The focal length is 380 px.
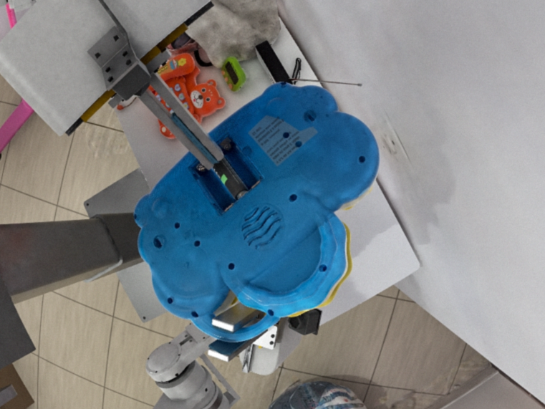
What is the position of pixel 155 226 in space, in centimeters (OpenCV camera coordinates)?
(-10.7, 2.1, 33.5)

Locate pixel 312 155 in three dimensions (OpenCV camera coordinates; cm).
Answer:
(3.2, -3.9, 30.2)

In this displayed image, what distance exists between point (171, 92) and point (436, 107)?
27.2cm

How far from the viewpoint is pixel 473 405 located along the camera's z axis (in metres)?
1.511

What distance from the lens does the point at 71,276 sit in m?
0.680

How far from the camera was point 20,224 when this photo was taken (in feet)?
1.908

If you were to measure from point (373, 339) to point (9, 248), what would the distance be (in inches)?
63.46

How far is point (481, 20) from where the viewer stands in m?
0.224

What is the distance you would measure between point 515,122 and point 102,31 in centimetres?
31.9

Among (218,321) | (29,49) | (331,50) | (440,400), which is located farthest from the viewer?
(440,400)

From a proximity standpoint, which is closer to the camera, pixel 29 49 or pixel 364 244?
pixel 29 49

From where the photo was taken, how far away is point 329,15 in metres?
0.521

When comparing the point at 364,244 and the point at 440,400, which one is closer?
the point at 364,244

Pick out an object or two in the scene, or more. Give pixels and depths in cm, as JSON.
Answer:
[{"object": "blue toy", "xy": [297, 171], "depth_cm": 30.5}, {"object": "black small radio", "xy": [274, 66], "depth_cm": 73.5}, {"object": "green digital timer", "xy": [236, 73], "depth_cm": 75.7}, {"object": "pink curved bar", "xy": [25, 114], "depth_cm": 174.7}]

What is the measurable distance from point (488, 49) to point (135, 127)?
755 millimetres

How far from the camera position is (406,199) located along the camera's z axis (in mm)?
668

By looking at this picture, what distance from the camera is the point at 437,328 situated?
170.3 centimetres

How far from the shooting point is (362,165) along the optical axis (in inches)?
11.44
